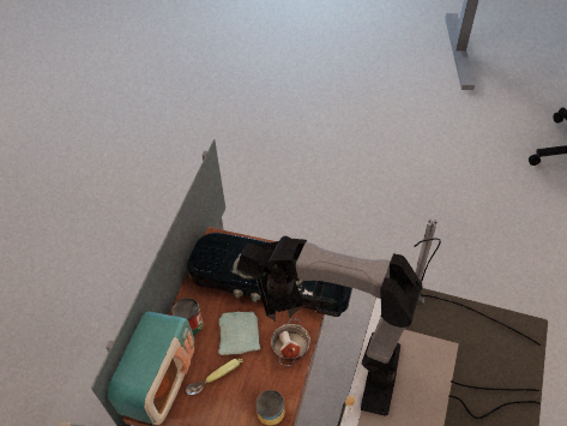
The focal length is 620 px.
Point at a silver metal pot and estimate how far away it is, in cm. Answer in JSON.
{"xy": [294, 329], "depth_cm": 161.3}
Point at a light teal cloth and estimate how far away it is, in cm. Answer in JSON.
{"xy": [233, 341], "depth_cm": 158.5}
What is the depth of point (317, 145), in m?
3.028
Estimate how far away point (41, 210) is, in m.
2.687
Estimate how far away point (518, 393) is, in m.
1.575
